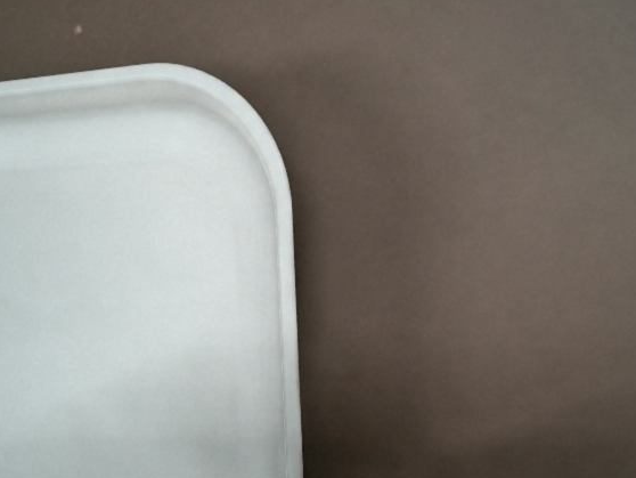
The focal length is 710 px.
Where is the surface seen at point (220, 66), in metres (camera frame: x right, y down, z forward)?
(-0.027, -0.047, 0.193)

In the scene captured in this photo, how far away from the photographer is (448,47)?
0.172 meters

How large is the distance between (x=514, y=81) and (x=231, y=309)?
0.285ft

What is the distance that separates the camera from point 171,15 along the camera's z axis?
0.198 metres

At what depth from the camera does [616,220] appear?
161 mm

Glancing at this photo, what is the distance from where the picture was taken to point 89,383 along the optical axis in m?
0.186

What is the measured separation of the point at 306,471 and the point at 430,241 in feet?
0.234

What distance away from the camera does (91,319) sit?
18.5cm

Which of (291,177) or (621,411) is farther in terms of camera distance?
(291,177)

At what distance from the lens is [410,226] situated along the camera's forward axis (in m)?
0.178

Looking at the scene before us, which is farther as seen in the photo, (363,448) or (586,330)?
(363,448)

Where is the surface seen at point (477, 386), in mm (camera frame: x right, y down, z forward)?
(39, 36, 174)

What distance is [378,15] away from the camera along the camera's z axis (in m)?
0.177

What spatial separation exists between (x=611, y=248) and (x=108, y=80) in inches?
4.82

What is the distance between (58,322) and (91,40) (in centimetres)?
8.2

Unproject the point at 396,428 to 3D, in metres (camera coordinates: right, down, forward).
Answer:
(0.020, 0.049, 0.182)

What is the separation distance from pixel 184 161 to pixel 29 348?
0.069m

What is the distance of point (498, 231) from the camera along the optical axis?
170mm

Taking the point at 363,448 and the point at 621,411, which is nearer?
the point at 621,411

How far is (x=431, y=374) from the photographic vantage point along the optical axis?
0.178 metres

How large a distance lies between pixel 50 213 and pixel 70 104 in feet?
0.100
